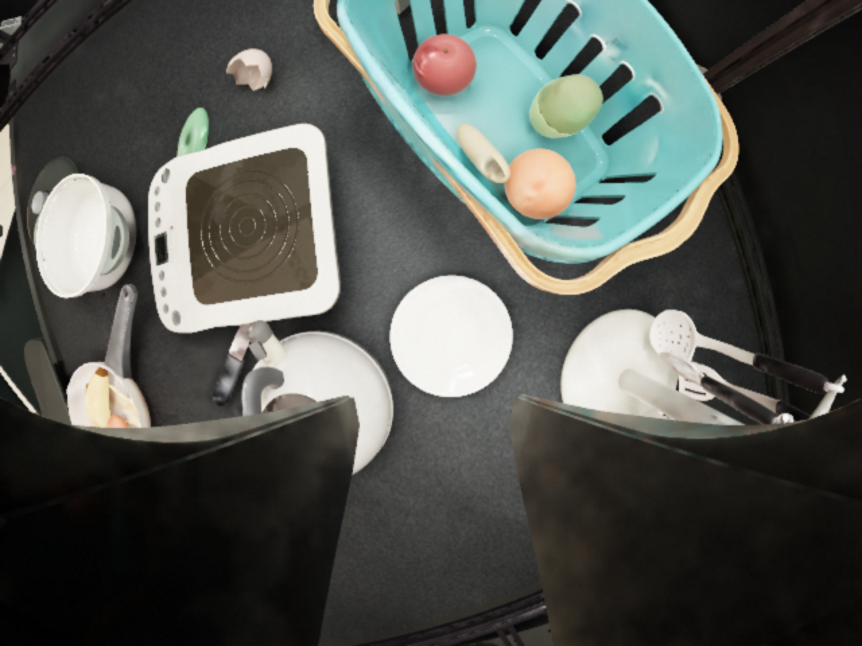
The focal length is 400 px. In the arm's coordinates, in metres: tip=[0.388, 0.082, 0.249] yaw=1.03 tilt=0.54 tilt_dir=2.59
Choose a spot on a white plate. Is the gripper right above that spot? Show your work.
White plate: at (433, 327)
Where the gripper would land: (430, 320)
Gap right in the picture ≈ 0.003 m
Gap up in the picture ≈ -0.005 m
Picture right, in the arm's axes = (cos(yaw), sin(yaw)) = (cos(1.03), sin(1.03)) = (0.515, 0.857)
Picture up, in the arm's axes = (-sin(yaw), cos(yaw)) = (-0.857, 0.515)
Move = gap right · picture right + gap up · picture up = 0.003 · (0.515, 0.857) + (-0.005) · (-0.857, 0.515) = (0.006, 0.000) m
Goal = tip + move = (0.388, 0.082) + (0.006, 0.000) = (0.394, 0.082) m
Distance to move = √(0.006² + 0.000²) = 0.006 m
Lined up (within 0.02 m)? 0.006 < 0.02, so yes
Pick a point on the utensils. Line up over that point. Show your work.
Utensils: at (752, 407)
Where the gripper would land: (430, 320)
Gap right in the picture ≈ 0.156 m
Gap up in the picture ≈ -0.023 m
Picture right, in the arm's axes = (cos(yaw), sin(yaw)) = (cos(1.03), sin(1.03)) = (0.515, 0.857)
Picture up, in the arm's axes = (-sin(yaw), cos(yaw)) = (-0.857, 0.515)
Move = gap right · picture right + gap up · picture up = 0.156 · (0.515, 0.857) + (-0.023) · (-0.857, 0.515) = (0.100, 0.122) m
Goal = tip + move = (0.388, 0.082) + (0.100, 0.122) = (0.488, 0.204) m
Distance to move = √(0.100² + 0.122²) = 0.158 m
Lined up already (within 0.02 m)? 0.158 ≥ 0.02, so no
